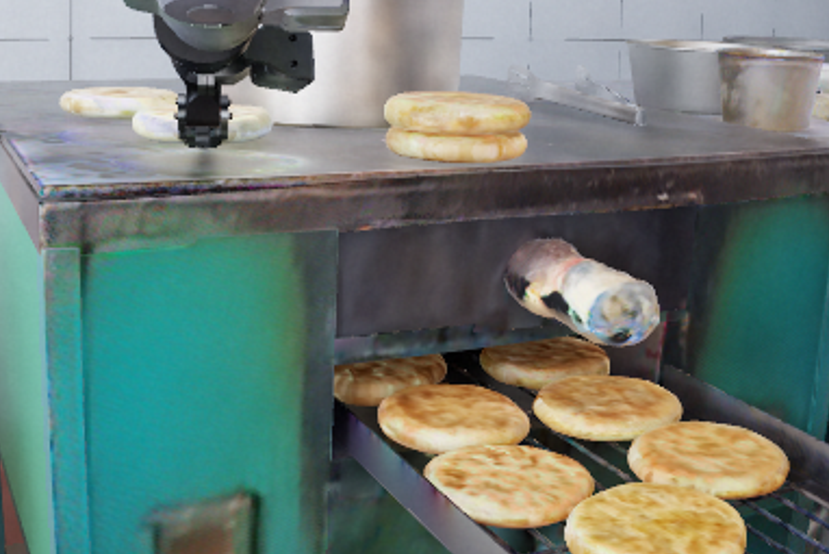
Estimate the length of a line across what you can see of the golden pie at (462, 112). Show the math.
True size: about 11.8 cm
Endpoints: (384, 112), (531, 112)
Apparent size = 531 - 384 = 147 px
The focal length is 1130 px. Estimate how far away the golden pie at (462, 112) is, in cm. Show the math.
Depth = focal length * true size / apparent size = 1130 * 11.8 / 147 = 90.7 cm
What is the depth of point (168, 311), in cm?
78.3
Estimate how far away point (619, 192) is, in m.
0.900
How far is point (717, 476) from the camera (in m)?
0.731
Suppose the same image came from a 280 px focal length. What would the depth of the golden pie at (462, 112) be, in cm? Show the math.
Depth = focal length * true size / apparent size = 280 * 11.8 / 147 = 22.5 cm
